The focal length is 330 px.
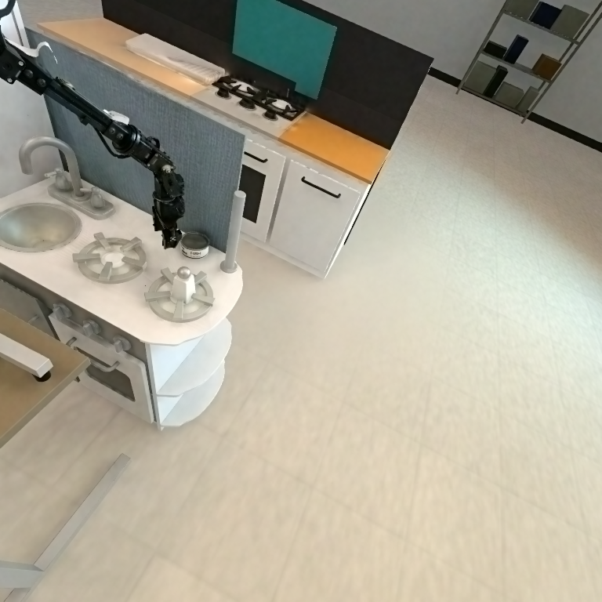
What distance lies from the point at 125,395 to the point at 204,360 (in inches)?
8.82

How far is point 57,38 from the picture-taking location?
1.30 meters

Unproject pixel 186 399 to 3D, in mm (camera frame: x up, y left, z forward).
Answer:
(-300, 347, 1012)

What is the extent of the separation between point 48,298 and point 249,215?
3.108 ft

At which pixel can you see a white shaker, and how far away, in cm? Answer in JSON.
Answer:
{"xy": [183, 291], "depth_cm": 66.3}

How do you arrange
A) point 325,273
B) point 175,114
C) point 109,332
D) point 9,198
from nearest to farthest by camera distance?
point 175,114 → point 109,332 → point 9,198 → point 325,273

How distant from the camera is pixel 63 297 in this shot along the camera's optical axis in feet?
2.08

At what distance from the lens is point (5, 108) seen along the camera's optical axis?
66.9 cm

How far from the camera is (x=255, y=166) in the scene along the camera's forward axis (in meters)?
1.33

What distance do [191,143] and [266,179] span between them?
716mm

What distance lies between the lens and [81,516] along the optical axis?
0.80 meters

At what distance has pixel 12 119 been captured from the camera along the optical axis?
69.0 centimetres

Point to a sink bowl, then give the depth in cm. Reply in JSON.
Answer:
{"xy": [52, 226], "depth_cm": 78.3}

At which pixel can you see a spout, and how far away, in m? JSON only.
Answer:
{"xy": [70, 158], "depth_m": 0.710}

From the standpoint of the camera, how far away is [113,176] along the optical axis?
2.629 ft

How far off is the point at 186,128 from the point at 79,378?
2.389 feet

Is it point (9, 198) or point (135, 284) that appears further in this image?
point (9, 198)

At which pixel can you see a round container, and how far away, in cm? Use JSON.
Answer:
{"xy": [190, 250], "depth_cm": 76.0}

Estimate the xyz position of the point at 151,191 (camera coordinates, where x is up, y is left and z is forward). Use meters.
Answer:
(0.258, 0.352, 0.783)

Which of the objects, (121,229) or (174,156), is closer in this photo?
(174,156)

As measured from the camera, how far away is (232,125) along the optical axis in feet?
4.14
